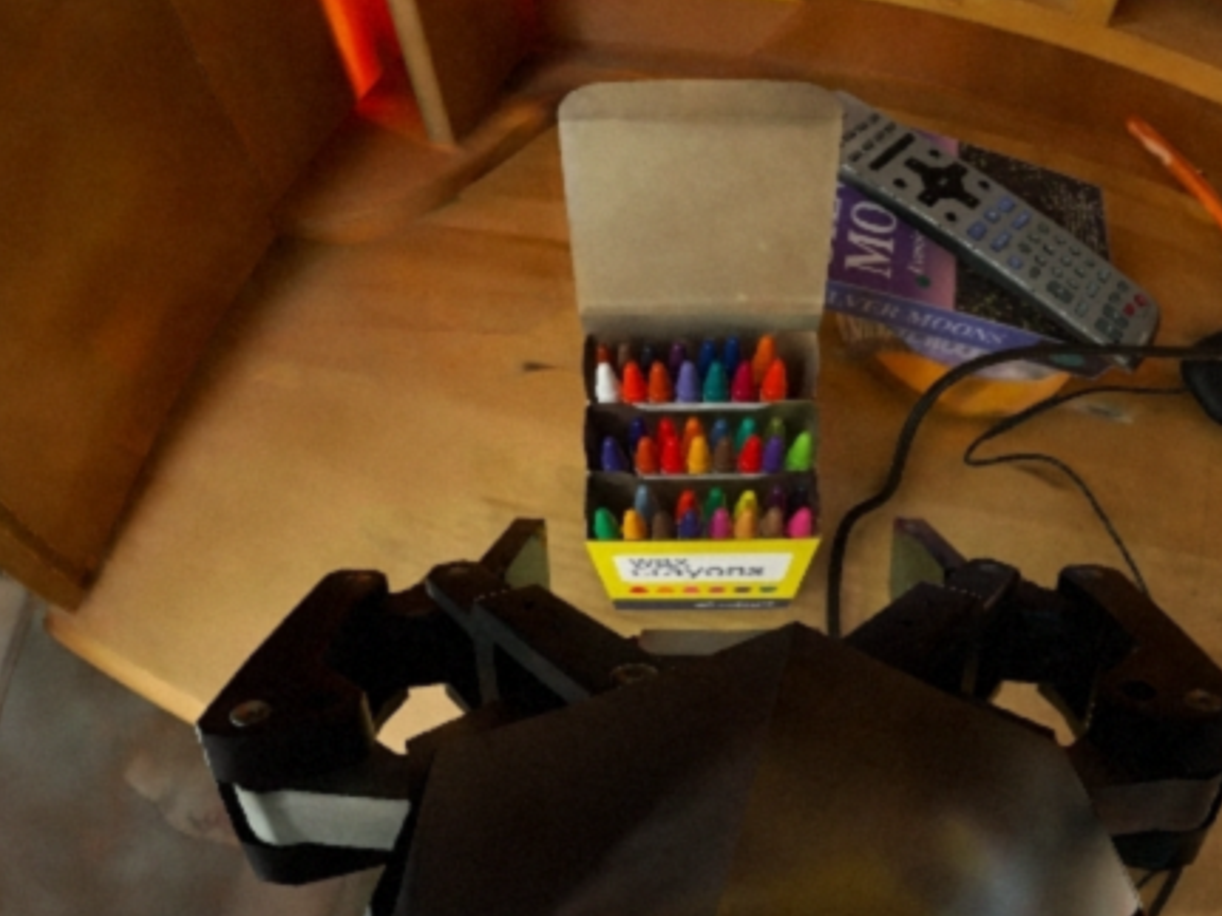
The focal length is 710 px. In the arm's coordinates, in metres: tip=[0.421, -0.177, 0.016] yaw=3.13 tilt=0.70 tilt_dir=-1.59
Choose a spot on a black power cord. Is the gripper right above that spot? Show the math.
Black power cord: pixel (832, 616)
Spot straight below the gripper: (711, 633)
Gap right in the picture ≈ 0.049 m
Gap up in the picture ≈ 0.006 m
Picture right, in the arm's axes = (cos(yaw), sin(yaw)) = (cos(3.13), sin(3.13)) = (-1.000, 0.012)
Picture up, in the arm's axes = (-sin(yaw), cos(yaw)) = (-0.012, -1.000)
Move = gap right · picture right + gap up · picture up = 0.049 · (-1.000, 0.012) + 0.006 · (-0.012, -1.000) = (-0.049, -0.005) m
Goal = tip + move = (0.421, -0.177) + (-0.049, -0.005) = (0.372, -0.182) m
Distance to move = √((-0.049)² + (-0.005)²) = 0.049 m
Lined up (within 0.02 m)? 0.049 ≥ 0.02, so no
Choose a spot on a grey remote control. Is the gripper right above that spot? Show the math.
Grey remote control: pixel (1007, 250)
Spot straight below the gripper: (711, 633)
Gap right in the picture ≈ 0.123 m
Gap up in the picture ≈ 0.134 m
Picture right, in the arm's axes = (cos(yaw), sin(yaw)) = (cos(3.13), sin(3.13)) = (-1.000, 0.012)
Picture up, in the arm's axes = (-sin(yaw), cos(yaw)) = (-0.012, -1.000)
Move = gap right · picture right + gap up · picture up = 0.123 · (-1.000, 0.012) + 0.134 · (-0.012, -1.000) = (-0.125, -0.133) m
Goal = tip + move = (0.421, -0.177) + (-0.125, -0.133) = (0.296, -0.310) m
Distance to move = √((-0.125)² + (-0.133)²) = 0.183 m
Lined up (within 0.02 m)? 0.183 ≥ 0.02, so no
